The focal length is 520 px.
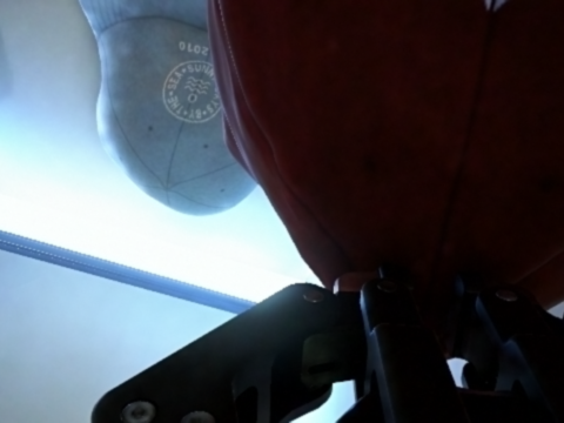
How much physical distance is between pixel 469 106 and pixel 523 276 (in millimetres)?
52

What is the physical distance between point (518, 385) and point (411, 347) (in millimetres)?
23

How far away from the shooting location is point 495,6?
11.0 centimetres

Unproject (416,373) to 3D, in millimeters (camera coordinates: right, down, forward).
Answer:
(22, 26, 84)

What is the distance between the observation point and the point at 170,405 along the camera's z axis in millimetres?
82

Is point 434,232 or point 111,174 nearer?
point 434,232

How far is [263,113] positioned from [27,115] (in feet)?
1.222

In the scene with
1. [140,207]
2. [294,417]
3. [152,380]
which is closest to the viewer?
[152,380]

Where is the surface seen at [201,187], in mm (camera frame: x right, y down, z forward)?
(-57, -17, 367)

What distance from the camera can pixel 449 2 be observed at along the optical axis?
10.9cm

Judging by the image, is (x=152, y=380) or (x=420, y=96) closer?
(x=152, y=380)

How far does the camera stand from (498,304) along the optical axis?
0.375 ft

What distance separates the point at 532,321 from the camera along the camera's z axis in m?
0.109

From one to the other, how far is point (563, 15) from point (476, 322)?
70 millimetres

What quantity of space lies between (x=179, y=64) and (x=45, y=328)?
12.14 inches

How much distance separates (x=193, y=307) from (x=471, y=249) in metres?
0.470

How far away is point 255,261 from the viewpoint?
587mm

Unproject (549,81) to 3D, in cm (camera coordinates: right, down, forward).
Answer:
(5.9, -2.9, 11.4)

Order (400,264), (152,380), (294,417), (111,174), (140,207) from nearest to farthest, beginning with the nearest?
(152,380) < (294,417) < (400,264) < (111,174) < (140,207)

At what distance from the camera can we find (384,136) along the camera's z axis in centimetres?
12.2

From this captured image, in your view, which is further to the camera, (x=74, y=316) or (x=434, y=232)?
(x=74, y=316)

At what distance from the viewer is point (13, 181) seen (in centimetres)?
50.9

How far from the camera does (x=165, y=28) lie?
32.6 cm
